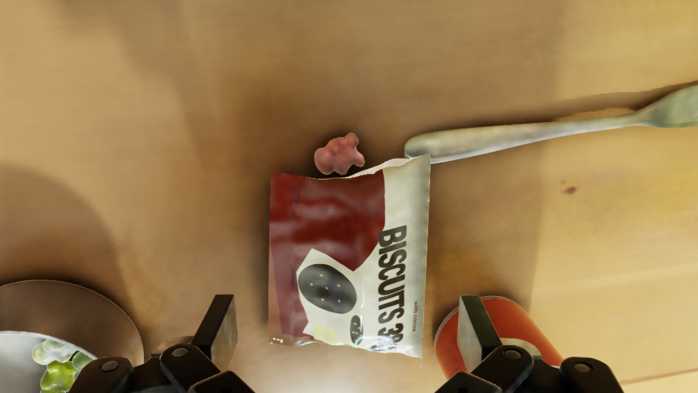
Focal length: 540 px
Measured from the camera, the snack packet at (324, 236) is 217 mm away.
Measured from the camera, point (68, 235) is 229 mm away.
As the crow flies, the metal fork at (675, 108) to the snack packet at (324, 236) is 176 mm.
